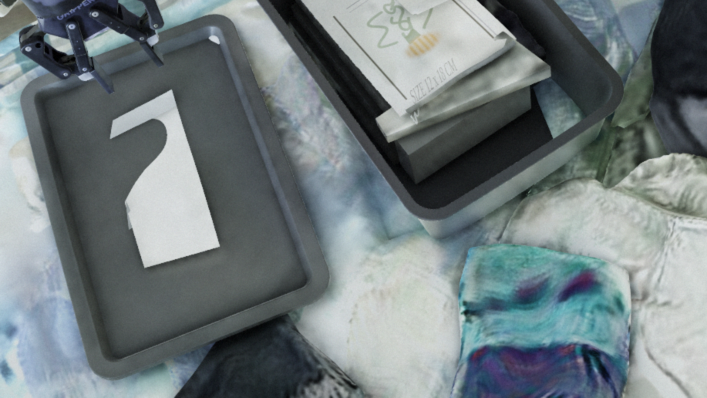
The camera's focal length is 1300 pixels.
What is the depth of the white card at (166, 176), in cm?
137.9
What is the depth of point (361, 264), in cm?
130.7
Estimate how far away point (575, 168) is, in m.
1.343
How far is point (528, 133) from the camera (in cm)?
137.6
